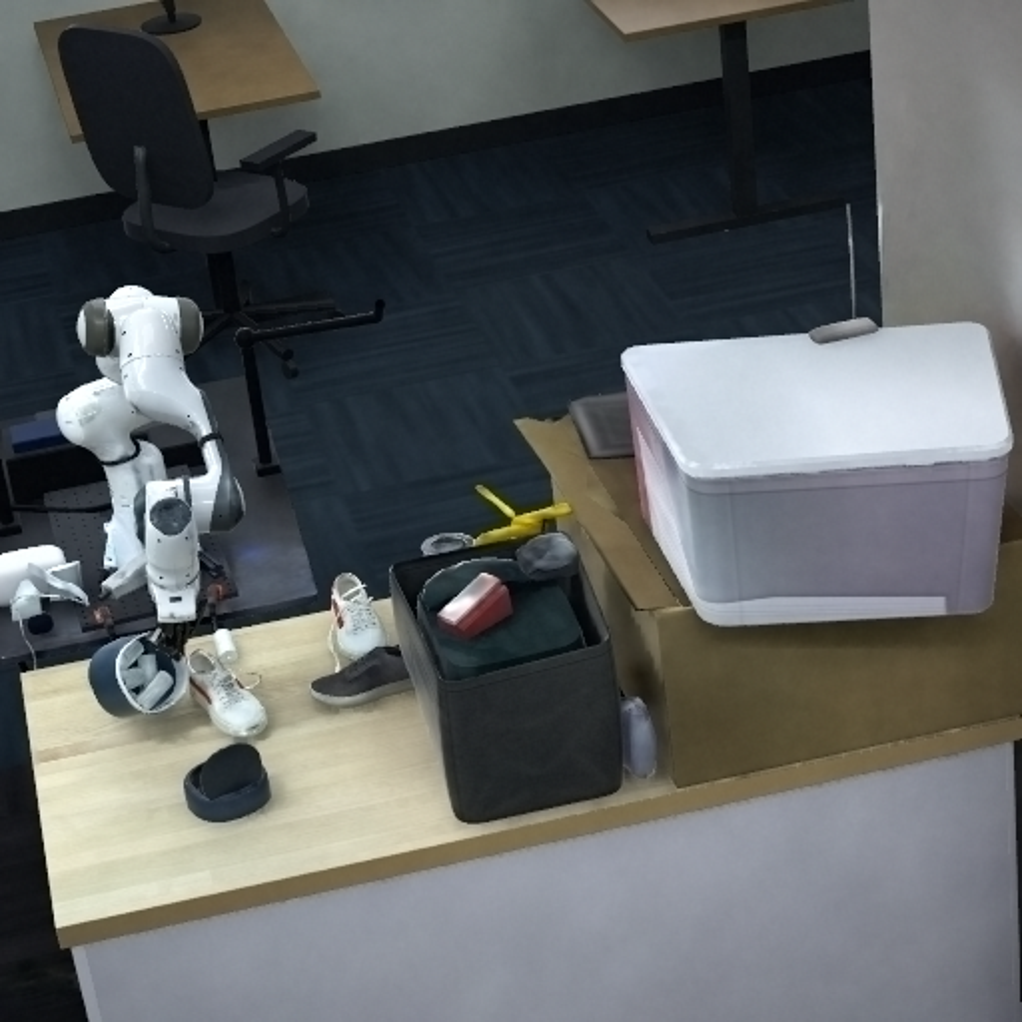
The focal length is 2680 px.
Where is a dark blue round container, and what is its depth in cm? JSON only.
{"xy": [108, 665], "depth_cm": 459.2}
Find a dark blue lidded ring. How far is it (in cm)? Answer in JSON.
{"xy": [238, 765], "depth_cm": 437.6}
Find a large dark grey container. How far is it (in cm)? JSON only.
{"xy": [539, 685], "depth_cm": 422.8}
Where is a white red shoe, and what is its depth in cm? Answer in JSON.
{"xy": [230, 707], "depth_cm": 463.3}
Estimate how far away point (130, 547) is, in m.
5.115
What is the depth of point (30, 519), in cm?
548.0
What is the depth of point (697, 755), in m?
4.323
